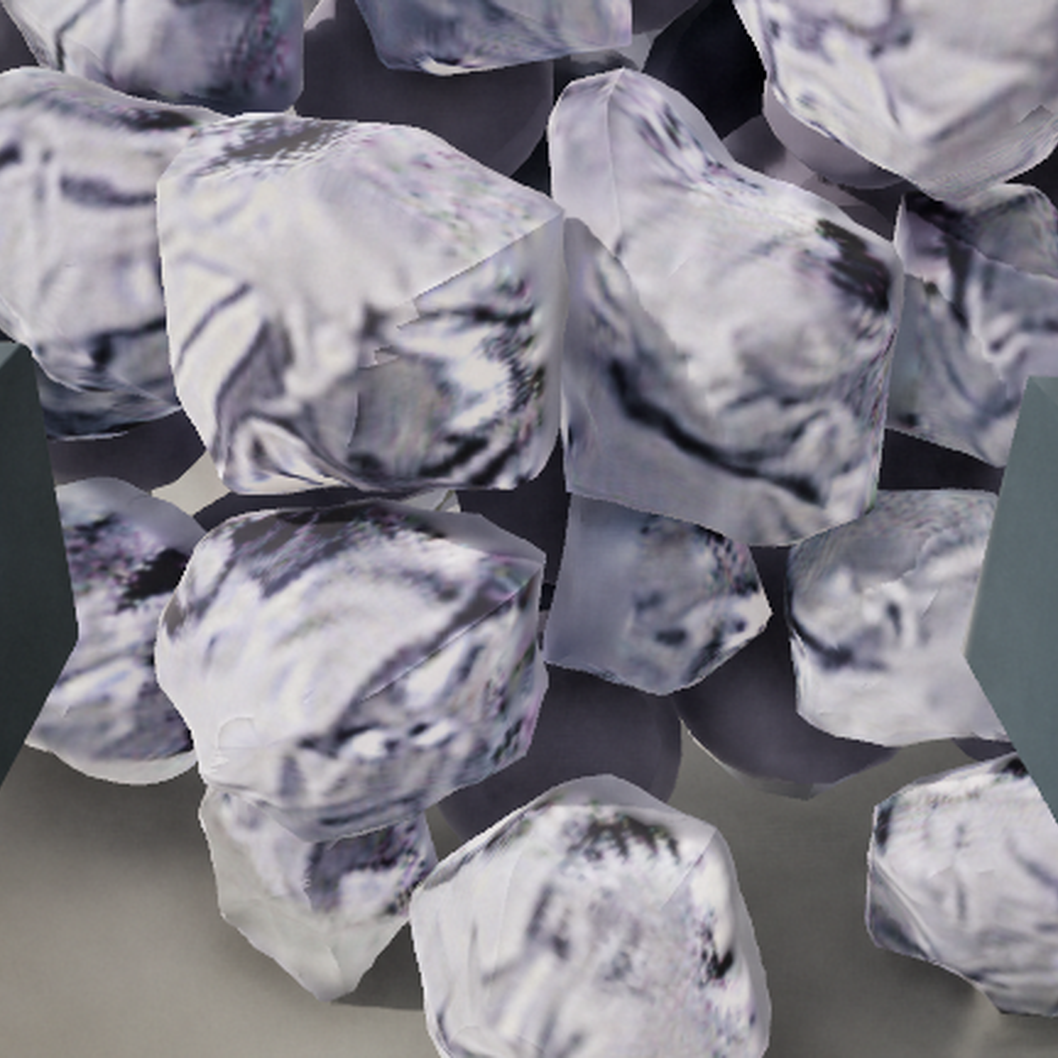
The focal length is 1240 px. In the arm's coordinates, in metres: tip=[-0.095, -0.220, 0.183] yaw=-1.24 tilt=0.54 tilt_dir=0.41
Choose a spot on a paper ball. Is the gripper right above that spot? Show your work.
Paper ball: pixel (329, 314)
Going straight down, the gripper lands at: (534, 538)
Offset right in the picture ≈ -0.018 m
Offset up in the picture ≈ 0.018 m
Picture right, in the arm's axes = (cos(yaw), sin(yaw)) = (cos(-1.24), sin(-1.24)) = (0.325, -0.946)
Picture up, in the arm's axes = (-sin(yaw), cos(yaw)) = (0.946, 0.325)
Move = offset right · picture right + offset up · picture up = -0.018 · (0.325, -0.946) + 0.018 · (0.946, 0.325) = (0.011, 0.023) m
Goal = tip + move = (-0.095, -0.220) + (0.011, 0.023) = (-0.084, -0.197) m
Length of the move = √(0.011² + 0.023²) = 0.025 m
Lined up (within 0.02 m)? 0.025 ≥ 0.02, so no
